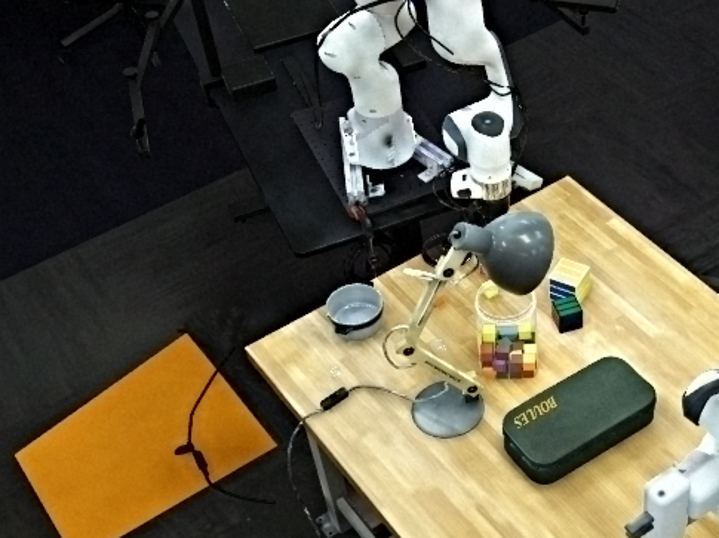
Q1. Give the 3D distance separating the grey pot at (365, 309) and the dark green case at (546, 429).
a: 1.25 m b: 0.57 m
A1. b: 0.57 m

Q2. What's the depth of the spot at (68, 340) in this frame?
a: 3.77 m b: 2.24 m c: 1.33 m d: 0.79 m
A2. a: 3.77 m

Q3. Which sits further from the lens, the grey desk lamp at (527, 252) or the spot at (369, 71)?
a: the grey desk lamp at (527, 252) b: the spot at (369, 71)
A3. b: the spot at (369, 71)

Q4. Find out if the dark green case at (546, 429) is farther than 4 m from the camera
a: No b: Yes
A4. a: No

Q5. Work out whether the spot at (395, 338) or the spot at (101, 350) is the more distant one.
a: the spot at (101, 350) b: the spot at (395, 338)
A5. a: the spot at (101, 350)

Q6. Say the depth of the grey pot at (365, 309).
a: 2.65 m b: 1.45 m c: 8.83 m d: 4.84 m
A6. a: 2.65 m

